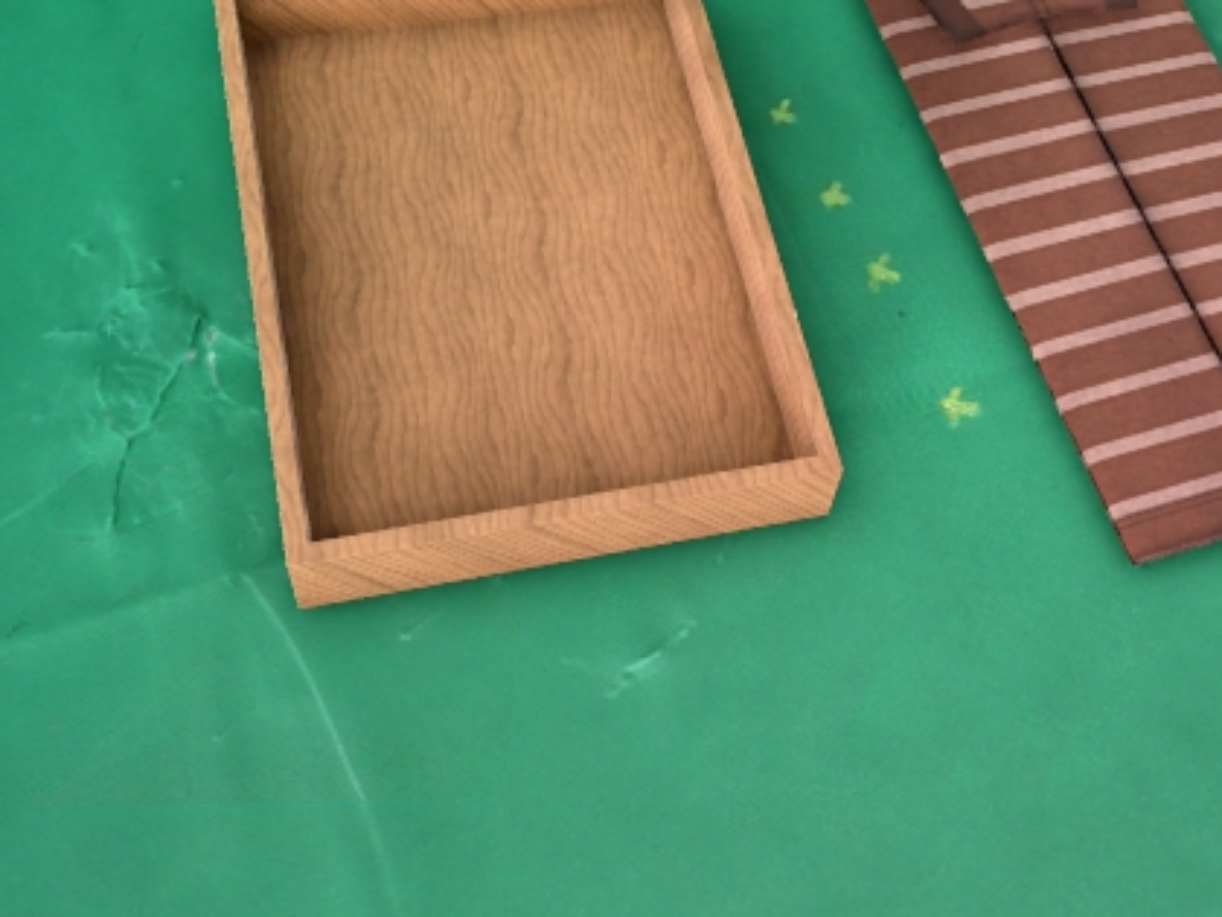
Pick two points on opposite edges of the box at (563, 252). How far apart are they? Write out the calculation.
Actual size ≈ 20.8 cm
Edge pixels: (251, 293), (770, 226)
Size in pixels = √((770 − 251)² + (293 − 226)²) = 523 px
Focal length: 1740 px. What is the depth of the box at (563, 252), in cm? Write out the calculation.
Depth = focal length × actual size / size in pixels = 1740 × 20.8 / 523 = 69.2 cm
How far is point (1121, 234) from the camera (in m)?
0.771
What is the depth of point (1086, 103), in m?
0.809
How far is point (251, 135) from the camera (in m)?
0.710
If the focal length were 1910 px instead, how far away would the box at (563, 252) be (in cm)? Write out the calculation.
Depth = focal length × actual size / size in pixels = 1910 × 20.8 / 523 = 76.0 cm
